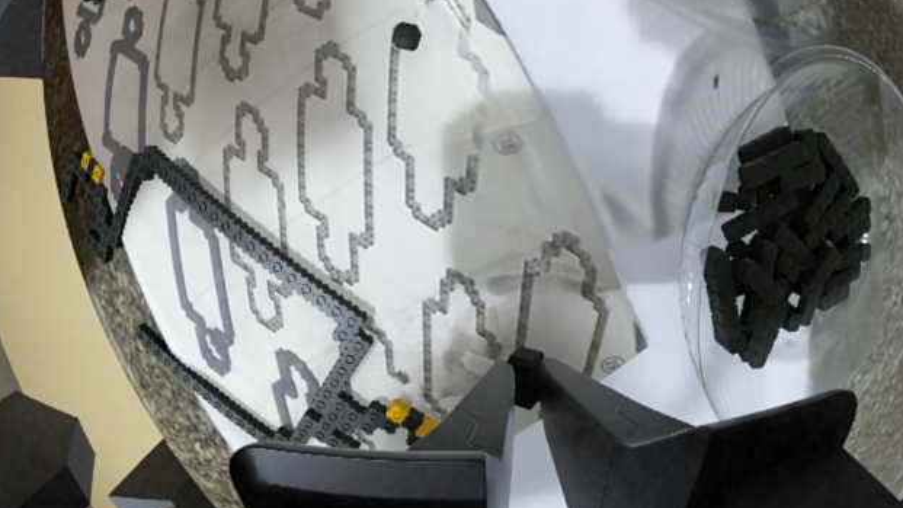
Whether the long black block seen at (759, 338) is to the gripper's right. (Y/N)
Y
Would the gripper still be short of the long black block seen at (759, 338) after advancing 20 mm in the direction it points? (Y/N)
Y
